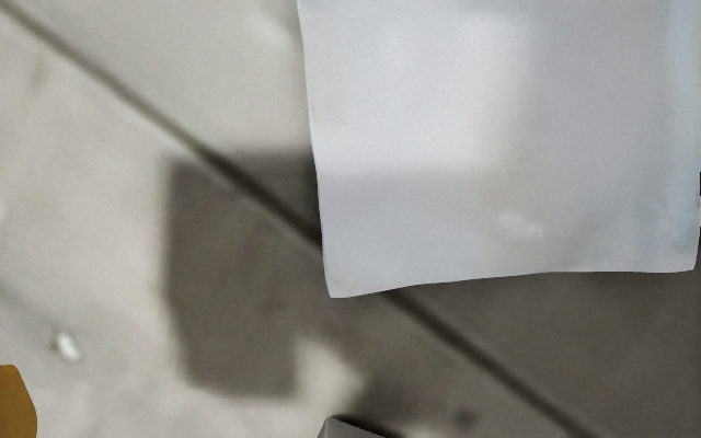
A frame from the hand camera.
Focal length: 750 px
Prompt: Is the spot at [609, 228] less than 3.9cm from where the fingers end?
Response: No.

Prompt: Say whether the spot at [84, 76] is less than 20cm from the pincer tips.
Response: Yes.

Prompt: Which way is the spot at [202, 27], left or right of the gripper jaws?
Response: left

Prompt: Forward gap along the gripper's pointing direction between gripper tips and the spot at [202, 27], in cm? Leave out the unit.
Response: 9.2

